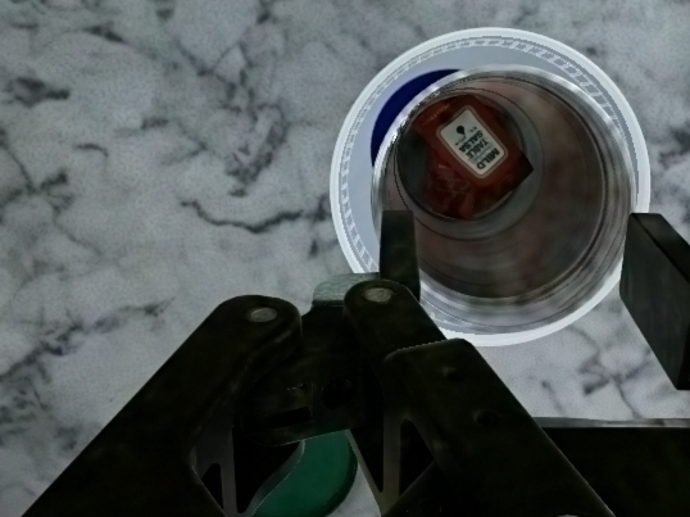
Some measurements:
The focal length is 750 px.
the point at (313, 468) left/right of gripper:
left
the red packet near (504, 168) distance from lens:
374mm
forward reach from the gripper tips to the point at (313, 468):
189mm
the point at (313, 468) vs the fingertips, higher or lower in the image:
lower
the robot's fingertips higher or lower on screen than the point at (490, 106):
lower
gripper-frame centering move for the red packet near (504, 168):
right by 31mm, down by 50mm
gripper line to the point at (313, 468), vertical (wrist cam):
down by 226mm
